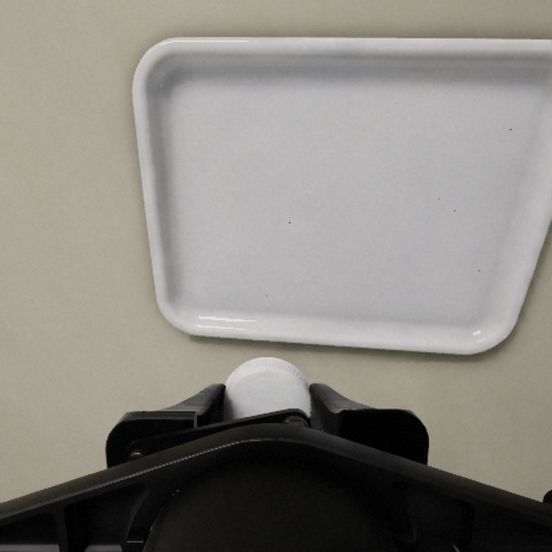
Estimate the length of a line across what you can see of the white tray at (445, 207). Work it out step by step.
Actual size: about 19.6 cm
Edge pixels: (360, 347), (362, 38)
Size in pixels = sqrt((362 - 360)^2 + (347 - 38)^2) = 309 px
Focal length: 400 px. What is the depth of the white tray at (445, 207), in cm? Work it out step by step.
Depth = focal length * actual size / size in pixels = 400 * 19.6 / 309 = 25.4 cm
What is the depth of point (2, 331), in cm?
35.1
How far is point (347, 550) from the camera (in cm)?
6.4
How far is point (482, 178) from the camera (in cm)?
25.1
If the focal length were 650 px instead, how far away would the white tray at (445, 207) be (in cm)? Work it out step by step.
Depth = focal length * actual size / size in pixels = 650 * 19.6 / 309 = 41.2 cm
